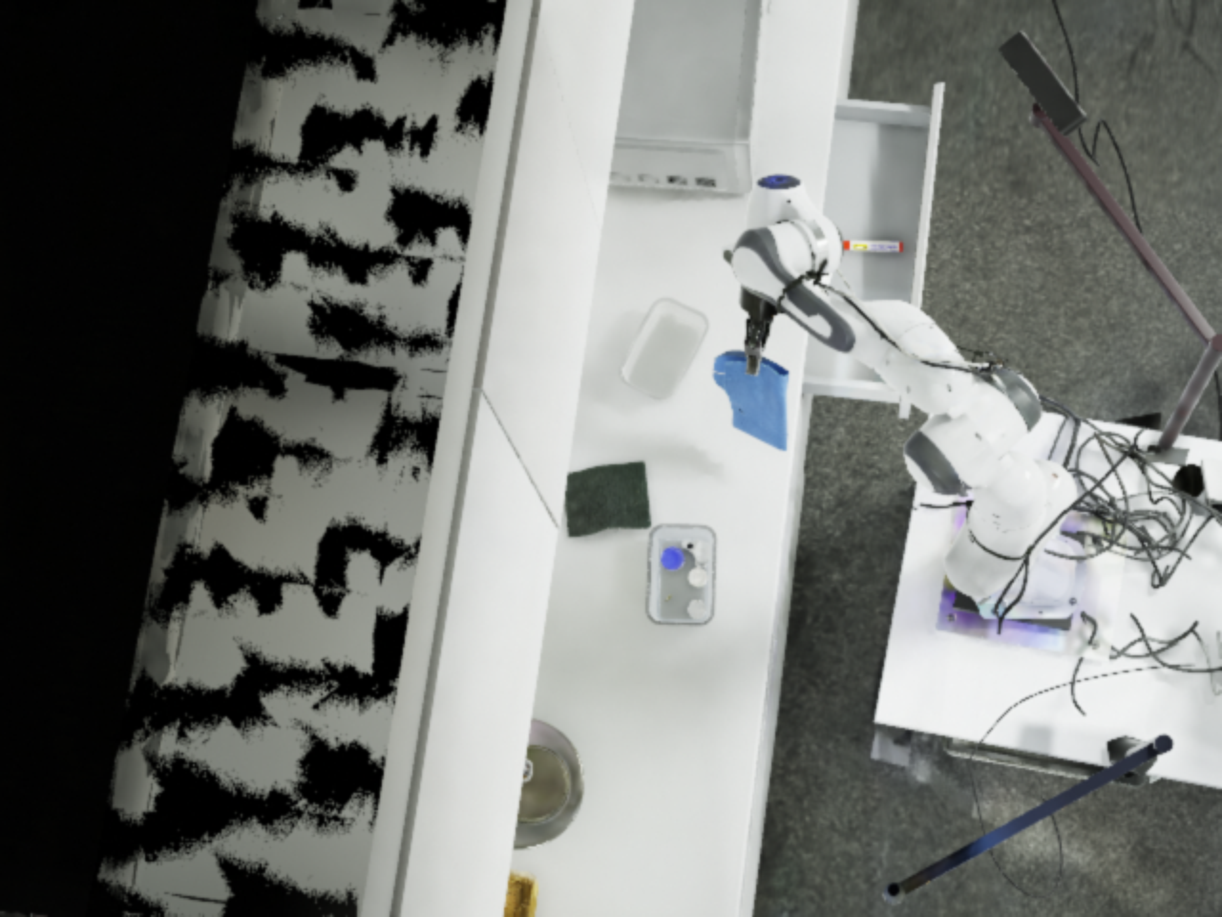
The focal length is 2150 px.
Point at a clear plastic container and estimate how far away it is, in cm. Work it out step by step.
Location: (661, 360)
Edges: (641, 393), (685, 305)
Size in the image = sqrt((685 - 641)^2 + (393 - 305)^2) = 98 px
Real size ≈ 17.4 cm
Depth = focal length * real size / size in the image = 2150 * 17.4 / 98 = 381.7 cm
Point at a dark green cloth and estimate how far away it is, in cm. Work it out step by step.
Location: (615, 509)
Edges: (565, 504), (648, 494)
Size in the image = sqrt((648 - 565)^2 + (504 - 494)^2) = 84 px
Real size ≈ 14.6 cm
Depth = focal length * real size / size in the image = 2150 * 14.6 / 84 = 373.7 cm
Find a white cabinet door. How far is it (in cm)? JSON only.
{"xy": [537, 362], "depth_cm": 272.7}
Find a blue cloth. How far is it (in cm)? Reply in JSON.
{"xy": [758, 409], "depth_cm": 359.4}
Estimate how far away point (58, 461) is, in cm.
480.3
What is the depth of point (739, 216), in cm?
383.9
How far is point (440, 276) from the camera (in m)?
2.413
